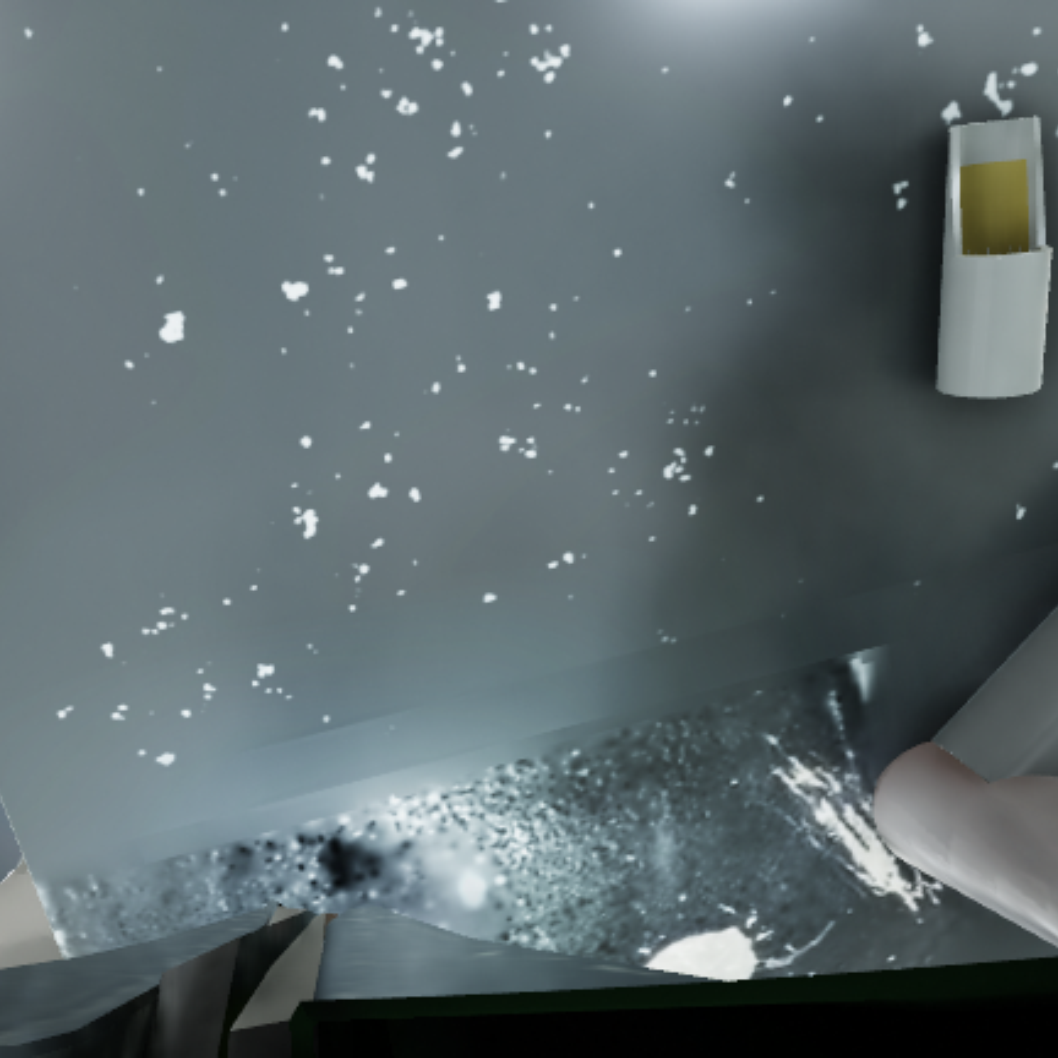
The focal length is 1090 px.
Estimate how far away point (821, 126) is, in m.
0.241
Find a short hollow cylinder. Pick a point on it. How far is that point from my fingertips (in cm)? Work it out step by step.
Where the fingertips would meet: pixel (318, 896), depth ≈ 8.4 cm
Short hollow cylinder: pixel (978, 187), depth ≈ 24.6 cm
Forward = object depth − fingertip depth = 24.6 − 8.4 = 16.2 cm
Right of the fingertips ≈ 14.0 cm
Down from the fingertips ≈ -10.5 cm
Distance = √(forward² + right² + down²) = √(16.2² + 14.0² + (-10.5)²) = 23.8 cm
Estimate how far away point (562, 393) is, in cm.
25.3
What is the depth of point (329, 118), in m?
0.230
